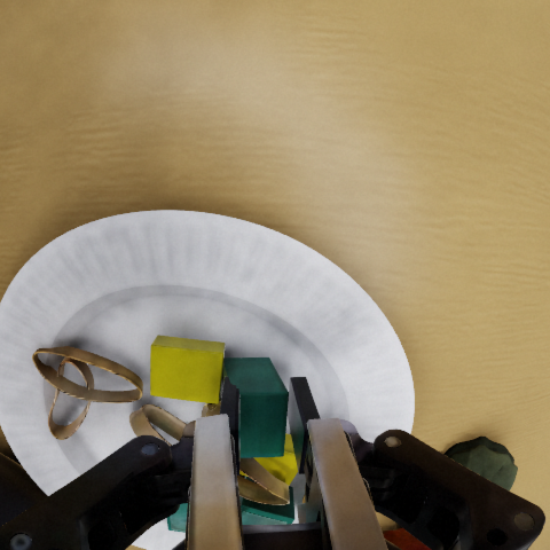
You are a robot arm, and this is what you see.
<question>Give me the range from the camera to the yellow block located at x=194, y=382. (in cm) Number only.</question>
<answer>13.9</answer>
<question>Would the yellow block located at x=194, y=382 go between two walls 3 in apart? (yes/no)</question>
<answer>yes</answer>
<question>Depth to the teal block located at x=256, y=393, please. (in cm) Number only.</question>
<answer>11.9</answer>
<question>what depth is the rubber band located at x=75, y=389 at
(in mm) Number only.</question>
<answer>135</answer>
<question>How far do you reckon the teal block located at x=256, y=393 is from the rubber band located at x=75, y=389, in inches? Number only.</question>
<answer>3.4</answer>
